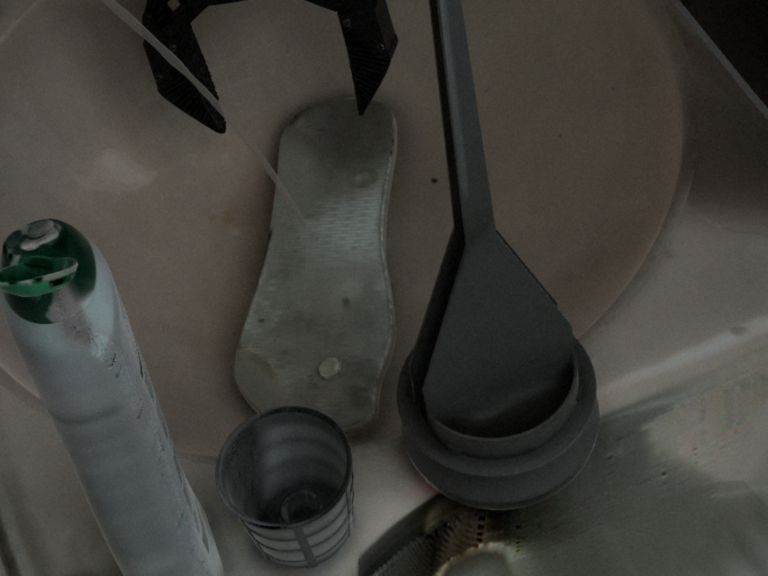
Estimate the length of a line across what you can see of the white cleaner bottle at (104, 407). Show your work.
Physical span ~ 4.4 cm
Endpoints: (54, 427), (153, 388)
Span in the image = sqrt((153 - 54)**2 + (427 - 388)**2) = 106 px
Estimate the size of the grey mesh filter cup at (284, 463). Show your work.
Physical span ~ 7.8 cm
Endpoints: (284, 406), (284, 566)
Span in the image = 566 - 406 = 160 px
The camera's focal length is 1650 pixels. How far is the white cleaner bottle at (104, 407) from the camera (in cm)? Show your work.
Depth = focal length * physical span / span in the image = 1650 * 4.4 / 106 = 68.5 cm
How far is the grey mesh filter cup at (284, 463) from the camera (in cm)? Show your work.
Depth = focal length * physical span / span in the image = 1650 * 7.8 / 160 = 80.4 cm
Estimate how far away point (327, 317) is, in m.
1.04
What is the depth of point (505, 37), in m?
1.11
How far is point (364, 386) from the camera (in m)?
1.00
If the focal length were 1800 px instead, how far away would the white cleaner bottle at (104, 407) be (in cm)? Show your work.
Depth = focal length * physical span / span in the image = 1800 * 4.4 / 106 = 74.7 cm
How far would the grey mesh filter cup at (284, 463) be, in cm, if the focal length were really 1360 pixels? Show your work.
Depth = focal length * physical span / span in the image = 1360 * 7.8 / 160 = 66.3 cm
